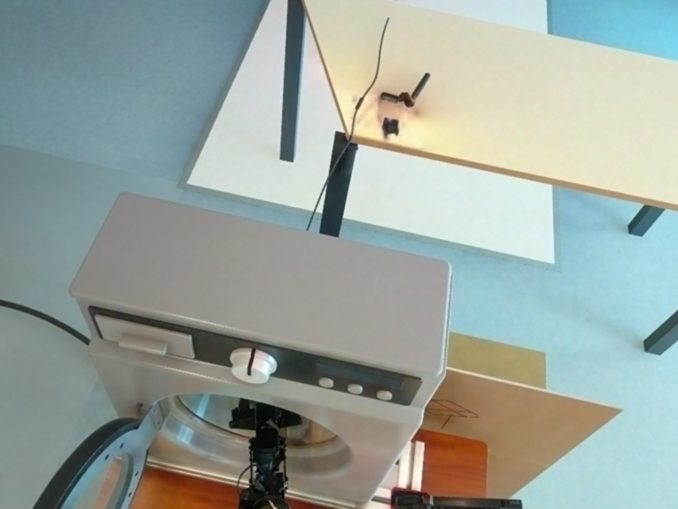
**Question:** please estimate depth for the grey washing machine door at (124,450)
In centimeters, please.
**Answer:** 75.0

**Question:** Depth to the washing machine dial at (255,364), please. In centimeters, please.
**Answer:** 62.8

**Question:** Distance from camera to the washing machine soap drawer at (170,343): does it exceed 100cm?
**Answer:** No

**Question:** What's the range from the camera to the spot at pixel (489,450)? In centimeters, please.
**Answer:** 120.5

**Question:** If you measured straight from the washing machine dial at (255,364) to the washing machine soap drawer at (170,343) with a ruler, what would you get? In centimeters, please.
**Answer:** 9.7

